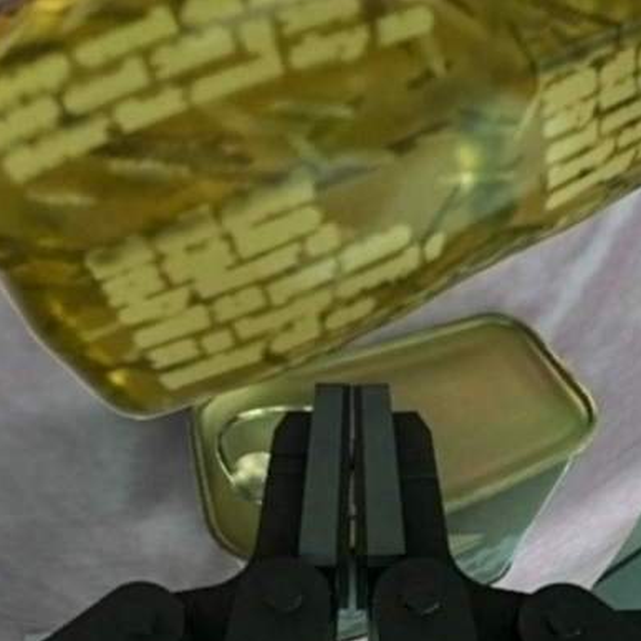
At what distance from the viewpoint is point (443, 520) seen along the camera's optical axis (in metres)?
0.075

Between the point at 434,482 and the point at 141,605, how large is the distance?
0.048 metres

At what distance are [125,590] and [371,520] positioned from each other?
1.40 inches

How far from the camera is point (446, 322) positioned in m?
0.141

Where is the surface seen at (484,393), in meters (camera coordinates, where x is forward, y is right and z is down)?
(0.124, 0.040, 0.019)

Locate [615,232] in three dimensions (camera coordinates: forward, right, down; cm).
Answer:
(14.2, 9.1, -2.5)

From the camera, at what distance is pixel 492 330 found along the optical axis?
0.460 feet

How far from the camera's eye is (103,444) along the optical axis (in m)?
0.133

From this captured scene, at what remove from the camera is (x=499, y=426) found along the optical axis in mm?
116

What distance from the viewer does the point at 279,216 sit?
4.8 cm

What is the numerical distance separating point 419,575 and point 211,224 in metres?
0.051

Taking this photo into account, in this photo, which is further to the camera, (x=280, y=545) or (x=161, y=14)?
(x=280, y=545)

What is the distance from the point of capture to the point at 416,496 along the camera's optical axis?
7.9 cm

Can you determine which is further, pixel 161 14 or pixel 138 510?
pixel 138 510

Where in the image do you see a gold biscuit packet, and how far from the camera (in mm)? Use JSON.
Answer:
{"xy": [494, 55], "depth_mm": 43}

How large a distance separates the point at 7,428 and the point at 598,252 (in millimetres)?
176

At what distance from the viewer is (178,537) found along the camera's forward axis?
0.564 ft
